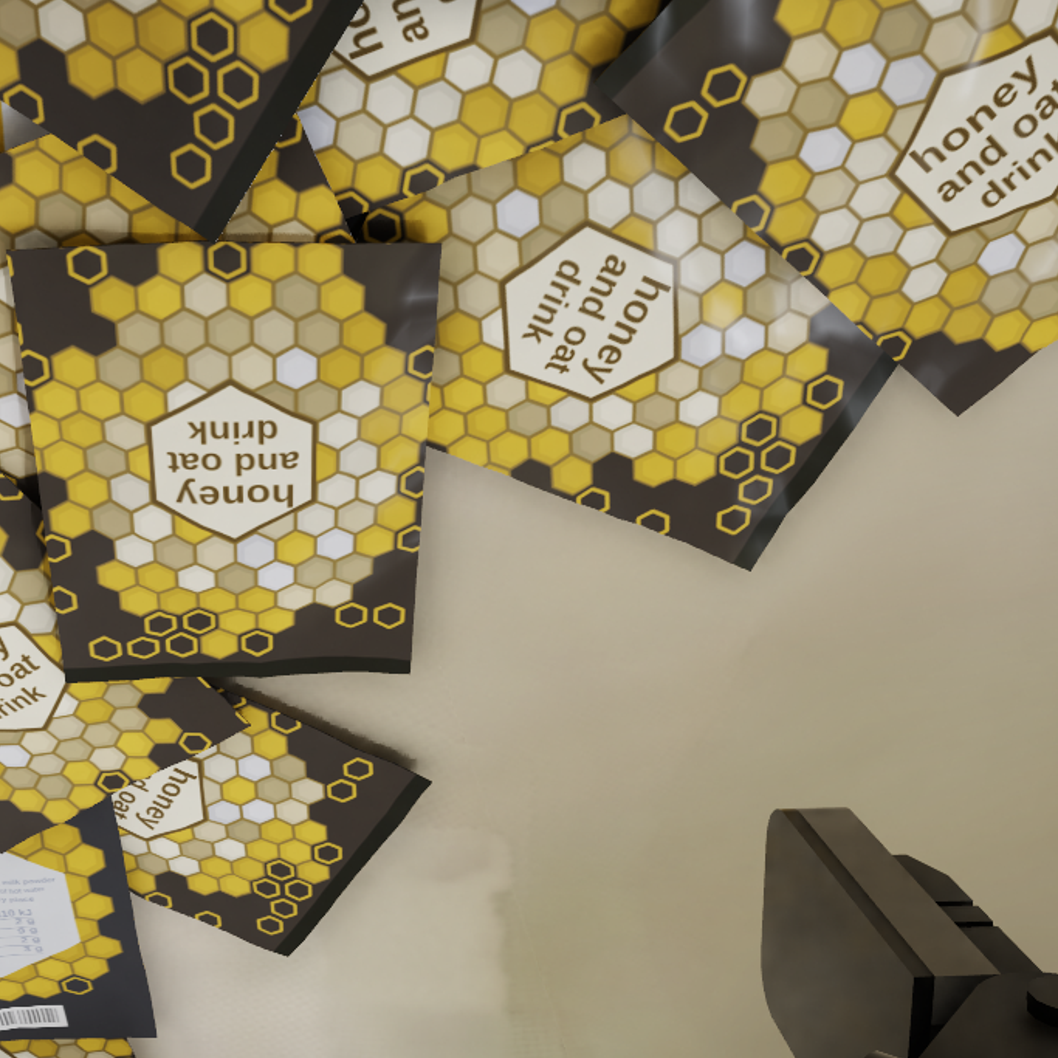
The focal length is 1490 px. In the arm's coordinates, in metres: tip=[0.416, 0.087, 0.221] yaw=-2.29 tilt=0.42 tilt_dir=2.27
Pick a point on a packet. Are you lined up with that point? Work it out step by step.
Packet: pixel (999, 33)
Going straight down, the gripper lands at: (377, 294)
Gap right in the picture ≈ 0.099 m
Gap up in the picture ≈ 0.045 m
Picture right, in the arm's axes = (cos(yaw), sin(yaw)) = (cos(-2.29), sin(-2.29)) = (-0.659, -0.752)
Picture up, in the arm's axes = (-sin(yaw), cos(yaw)) = (0.752, -0.659)
Move = gap right × picture right + gap up × picture up = 0.099 × (-0.659, -0.752) + 0.045 × (0.752, -0.659) = (-0.031, -0.104) m
Target = tip + move = (0.416, 0.087) + (-0.031, -0.104) = (0.385, -0.017) m
Distance to move = √((-0.031)² + (-0.104)²) = 0.109 m
Lined up (within 0.02 m)? 0.109 ≥ 0.02, so no
